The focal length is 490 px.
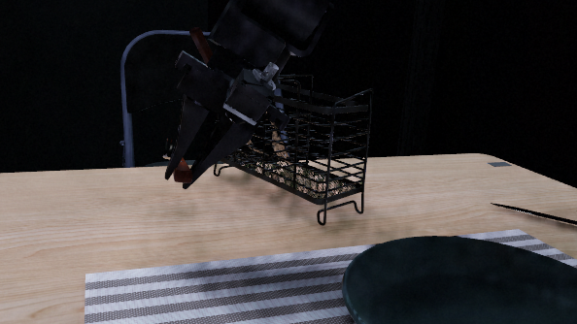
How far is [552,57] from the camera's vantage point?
179.9 centimetres

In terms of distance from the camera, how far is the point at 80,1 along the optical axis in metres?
1.647

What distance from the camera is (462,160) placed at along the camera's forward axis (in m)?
0.836

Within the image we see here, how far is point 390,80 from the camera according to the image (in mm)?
2134

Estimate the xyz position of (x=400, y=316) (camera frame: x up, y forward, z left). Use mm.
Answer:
(-113, 367, -81)

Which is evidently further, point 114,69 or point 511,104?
point 511,104

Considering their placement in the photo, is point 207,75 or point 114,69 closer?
point 207,75

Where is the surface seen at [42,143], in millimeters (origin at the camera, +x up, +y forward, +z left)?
(69, 1746, 894)

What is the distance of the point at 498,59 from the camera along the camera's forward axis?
77.13 inches

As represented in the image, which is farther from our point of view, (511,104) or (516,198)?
(511,104)

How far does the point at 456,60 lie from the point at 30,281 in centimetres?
205.7

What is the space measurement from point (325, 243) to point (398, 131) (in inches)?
69.98

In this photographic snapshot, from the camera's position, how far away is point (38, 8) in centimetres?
161.3

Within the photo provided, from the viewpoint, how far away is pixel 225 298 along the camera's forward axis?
38.6cm

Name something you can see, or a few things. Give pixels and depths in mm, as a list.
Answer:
- black wire utensil holder [341,110]: 514 mm

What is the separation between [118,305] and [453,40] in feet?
6.773

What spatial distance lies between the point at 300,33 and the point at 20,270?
30.7cm

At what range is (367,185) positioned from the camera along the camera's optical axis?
2.230 ft
